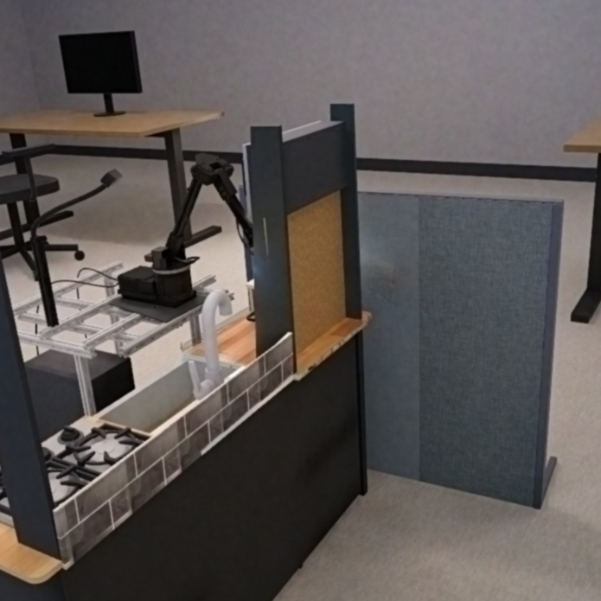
Operator: Quick sanity check: the spot at pixel (223, 317) more than 500 cm out from the camera?
Robot: no
Operator: Which of the spot at pixel (233, 451) and the spot at pixel (321, 241) is at the greater distance from the camera?
Robot: spot at pixel (321, 241)
Operator: Say how far the spot at pixel (495, 572) is from the tap spout seen at (226, 303). I need it in centimeters. Just the number.
Robot: 92
Operator: Compare the spot at pixel (595, 387) with the tap spout seen at (226, 303): which one is closer to the camera?
Robot: tap spout seen at (226, 303)
Operator: Along the viewing direction, how far away is the spot at pixel (537, 516)? I need it in centimeters. Just the number.
Robot: 195
Operator: How far back from the lens is the spot at pixel (495, 572)? I need it in centimeters. Just the number.
Robot: 177
